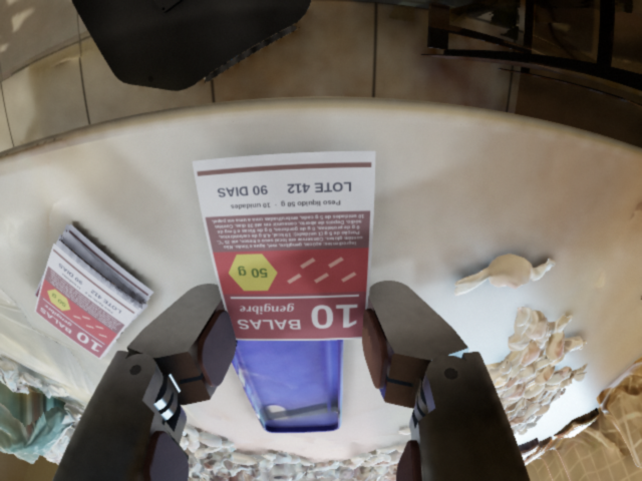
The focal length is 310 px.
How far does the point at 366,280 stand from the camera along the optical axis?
0.131 meters

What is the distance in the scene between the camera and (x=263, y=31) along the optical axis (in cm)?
50.1

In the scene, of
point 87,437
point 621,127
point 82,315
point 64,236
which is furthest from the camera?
point 621,127

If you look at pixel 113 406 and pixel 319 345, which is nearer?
pixel 113 406

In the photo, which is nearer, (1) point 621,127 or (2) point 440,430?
(2) point 440,430

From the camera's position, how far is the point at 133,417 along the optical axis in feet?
0.248

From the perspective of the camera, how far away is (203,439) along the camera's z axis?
28.9 centimetres

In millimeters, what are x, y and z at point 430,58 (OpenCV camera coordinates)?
(322, -533, 762)

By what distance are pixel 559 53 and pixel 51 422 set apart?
4.298 ft

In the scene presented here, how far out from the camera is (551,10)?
1.764ft

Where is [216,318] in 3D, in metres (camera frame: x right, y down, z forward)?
(-0.045, 0.034, 0.126)

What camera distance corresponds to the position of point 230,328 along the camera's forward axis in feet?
0.457

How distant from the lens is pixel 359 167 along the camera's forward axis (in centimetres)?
10.8

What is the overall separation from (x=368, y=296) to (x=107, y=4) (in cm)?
76.9

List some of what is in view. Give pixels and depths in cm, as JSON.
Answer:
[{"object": "red label card", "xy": [296, 212], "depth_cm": 11.6}]

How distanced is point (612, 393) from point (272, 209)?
0.778 m

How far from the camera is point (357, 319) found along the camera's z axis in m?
0.142

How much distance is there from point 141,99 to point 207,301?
36.89 inches
